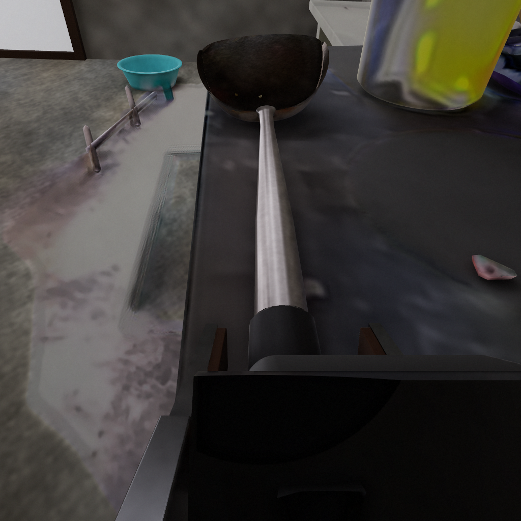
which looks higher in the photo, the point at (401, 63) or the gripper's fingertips In the photo, the point at (401, 63) appears higher than the gripper's fingertips.
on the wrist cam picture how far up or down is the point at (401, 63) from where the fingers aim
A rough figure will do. The up/down offset of the point at (401, 63) from the tool axis, in the tool frame, is 12 centimeters up.
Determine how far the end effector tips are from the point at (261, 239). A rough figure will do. The distance from the fingertips to the point at (261, 239) is 5 centimeters.
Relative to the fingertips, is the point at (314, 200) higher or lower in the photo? In the photo, the point at (314, 200) appears higher than the fingertips.
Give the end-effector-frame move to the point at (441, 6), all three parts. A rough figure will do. Using the gripper's own axes, the move from the fingertips to the point at (441, 6) is 11 centimeters right, 15 centimeters up and 19 centimeters forward.
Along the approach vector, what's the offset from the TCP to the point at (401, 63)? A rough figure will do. In the pointing direction, the distance still to close between the jaws and the point at (401, 63) is 21 centimeters.
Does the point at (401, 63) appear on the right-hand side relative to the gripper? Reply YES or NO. YES
